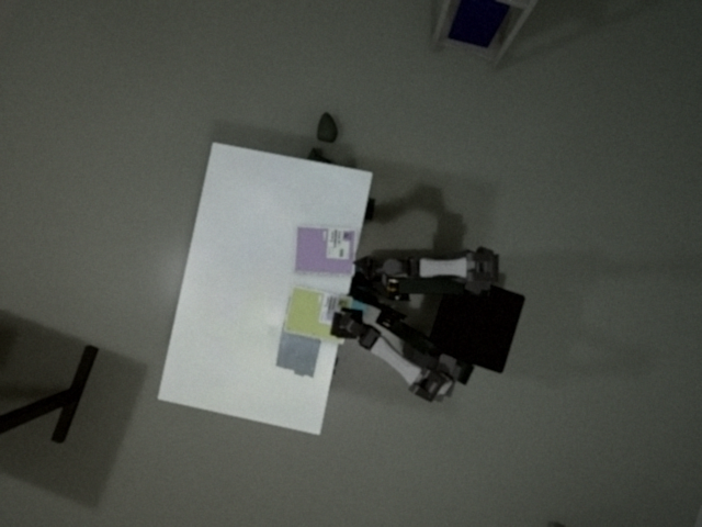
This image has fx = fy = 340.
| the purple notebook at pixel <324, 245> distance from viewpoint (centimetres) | 145 |
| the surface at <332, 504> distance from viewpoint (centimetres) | 214 |
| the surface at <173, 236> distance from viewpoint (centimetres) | 223 |
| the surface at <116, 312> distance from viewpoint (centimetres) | 223 |
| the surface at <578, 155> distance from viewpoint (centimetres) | 217 |
